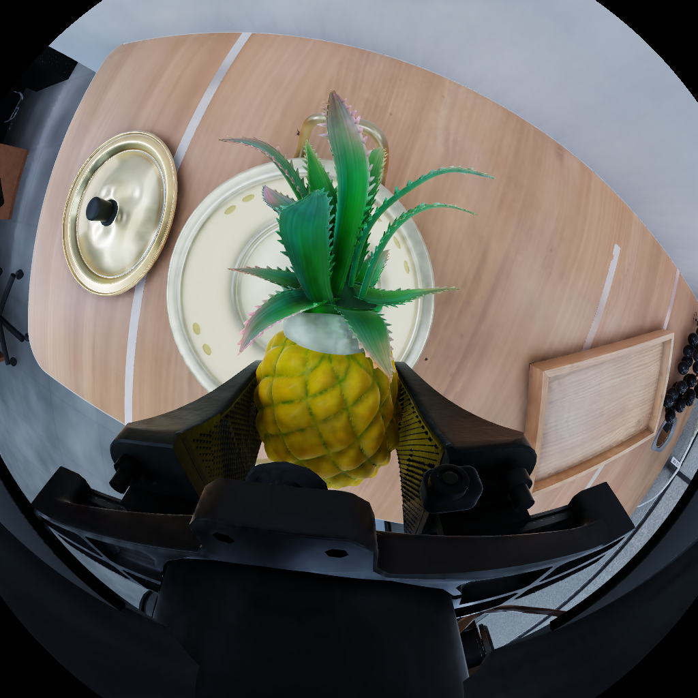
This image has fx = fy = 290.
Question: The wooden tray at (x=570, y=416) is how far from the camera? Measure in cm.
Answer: 25.2 cm

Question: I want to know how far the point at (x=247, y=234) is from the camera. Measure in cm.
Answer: 20.7 cm

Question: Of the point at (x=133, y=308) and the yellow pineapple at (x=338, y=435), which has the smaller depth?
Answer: the yellow pineapple at (x=338, y=435)

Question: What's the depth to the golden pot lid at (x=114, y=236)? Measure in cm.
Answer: 20.1 cm

